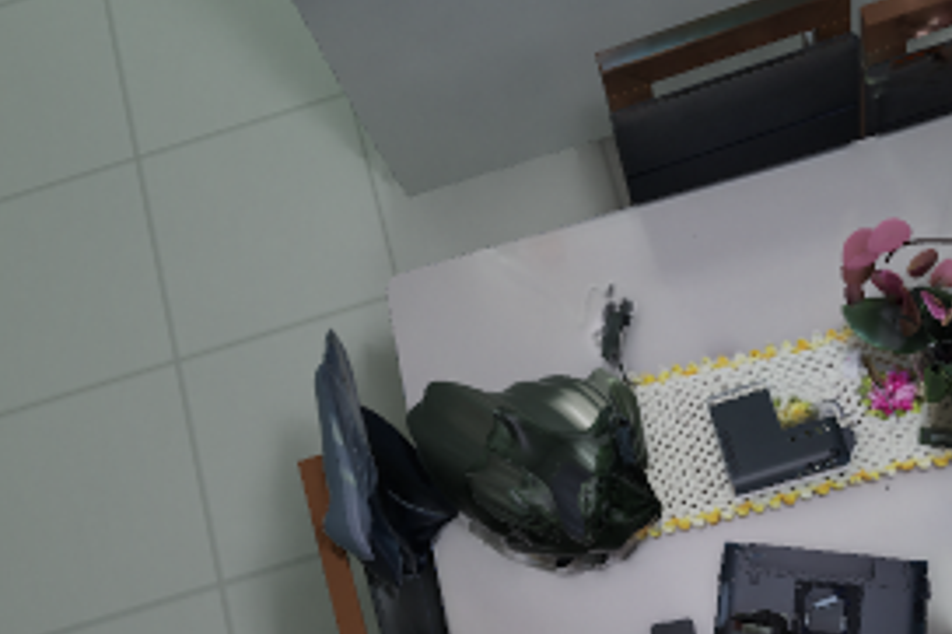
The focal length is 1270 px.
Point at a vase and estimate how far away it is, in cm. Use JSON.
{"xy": [939, 355], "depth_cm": 204.7}
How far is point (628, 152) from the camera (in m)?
2.38
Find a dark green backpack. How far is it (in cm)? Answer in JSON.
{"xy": [523, 485], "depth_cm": 204.7}
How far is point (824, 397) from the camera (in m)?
2.26
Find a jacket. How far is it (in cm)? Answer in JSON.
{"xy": [393, 485], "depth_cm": 226.0}
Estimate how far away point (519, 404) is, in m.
2.12
